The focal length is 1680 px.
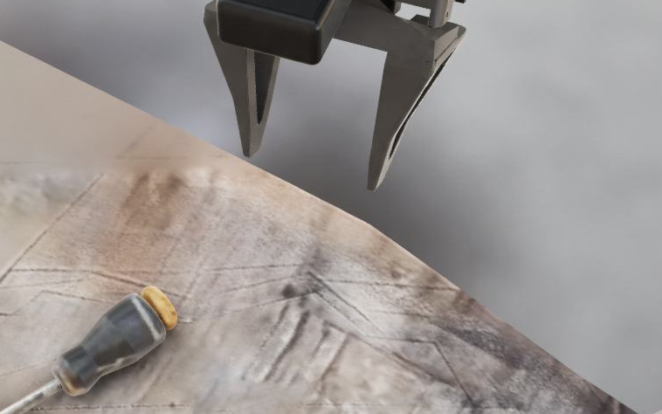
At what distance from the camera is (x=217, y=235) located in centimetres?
89.2

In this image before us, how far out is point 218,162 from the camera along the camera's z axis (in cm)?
92.4

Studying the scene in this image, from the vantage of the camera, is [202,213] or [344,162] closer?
[202,213]

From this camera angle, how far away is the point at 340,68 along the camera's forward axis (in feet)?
6.391

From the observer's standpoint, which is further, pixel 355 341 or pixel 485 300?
pixel 485 300

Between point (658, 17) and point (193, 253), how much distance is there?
4.003 ft

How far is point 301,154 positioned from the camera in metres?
1.877

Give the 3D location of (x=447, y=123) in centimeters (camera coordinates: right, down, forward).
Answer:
(13.2, -9.4, 190.0)

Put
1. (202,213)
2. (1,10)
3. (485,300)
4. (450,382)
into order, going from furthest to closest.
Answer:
(1,10) → (485,300) → (202,213) → (450,382)

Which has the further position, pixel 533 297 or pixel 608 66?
pixel 608 66

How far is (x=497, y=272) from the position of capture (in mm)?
1783

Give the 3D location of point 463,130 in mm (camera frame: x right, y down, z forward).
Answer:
(149, -86, 1894)

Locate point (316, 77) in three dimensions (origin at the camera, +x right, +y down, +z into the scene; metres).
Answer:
(-0.017, -0.150, 1.941)

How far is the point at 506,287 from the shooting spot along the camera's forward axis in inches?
69.75

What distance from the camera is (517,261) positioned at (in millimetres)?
1791

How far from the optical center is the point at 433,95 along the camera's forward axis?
6.310 ft

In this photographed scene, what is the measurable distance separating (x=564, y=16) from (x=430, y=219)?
33.8cm

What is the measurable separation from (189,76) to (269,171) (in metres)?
0.168

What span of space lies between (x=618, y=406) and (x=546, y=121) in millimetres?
1082

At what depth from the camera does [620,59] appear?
6.401 feet

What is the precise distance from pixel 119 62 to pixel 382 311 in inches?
45.17

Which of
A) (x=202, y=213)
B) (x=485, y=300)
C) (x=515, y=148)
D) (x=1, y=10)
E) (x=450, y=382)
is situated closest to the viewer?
(x=450, y=382)

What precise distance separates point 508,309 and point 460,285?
0.058 m
